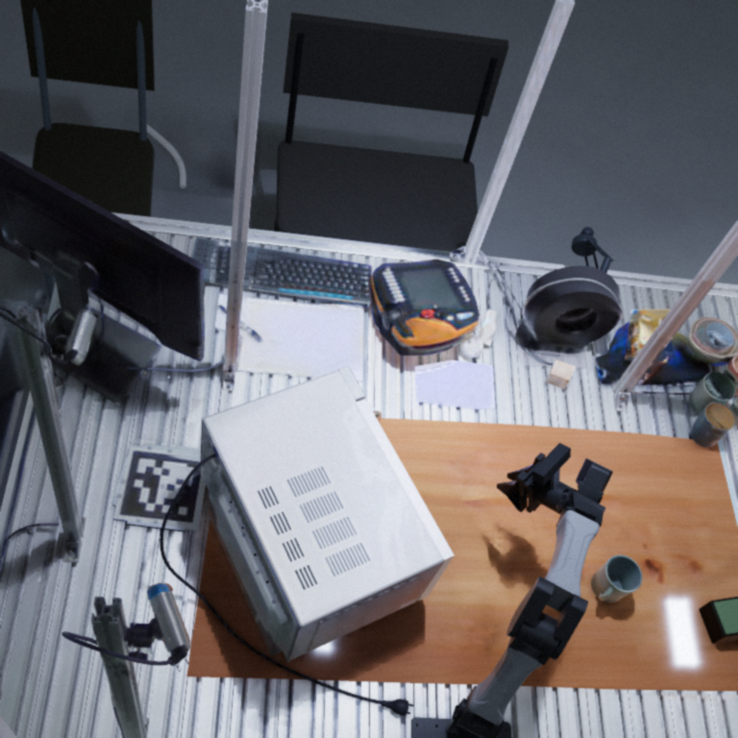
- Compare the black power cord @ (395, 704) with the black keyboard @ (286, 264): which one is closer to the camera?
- Looks like the black power cord.
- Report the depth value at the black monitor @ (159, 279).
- Approximately 1.82 m.
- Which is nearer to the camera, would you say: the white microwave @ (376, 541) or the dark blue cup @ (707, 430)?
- The white microwave, by the look of it.
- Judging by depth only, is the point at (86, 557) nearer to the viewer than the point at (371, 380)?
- Yes.
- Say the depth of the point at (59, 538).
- 1.93 m.
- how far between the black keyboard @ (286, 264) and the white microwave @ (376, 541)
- About 0.87 m, straight-line.
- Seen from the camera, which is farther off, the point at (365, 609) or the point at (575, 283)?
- Looks like the point at (575, 283).
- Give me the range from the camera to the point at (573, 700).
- The depth is 1.92 m.
